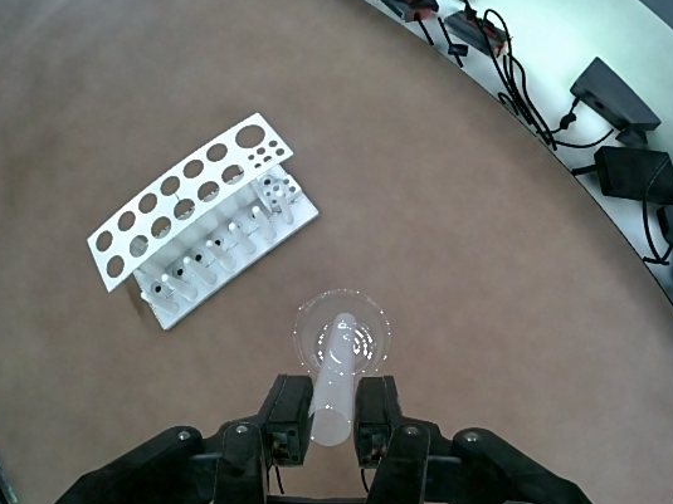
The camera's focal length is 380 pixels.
Measured sideways from the fingers, the position of the white test tube rack at (x=157, y=260) is 218 mm to the left.
Along where the gripper points, the separation between its tips and the white test tube rack at (x=157, y=260) is 230 mm.
To be aimed dead at the white test tube rack at (x=157, y=260), I should move in my camera view up.
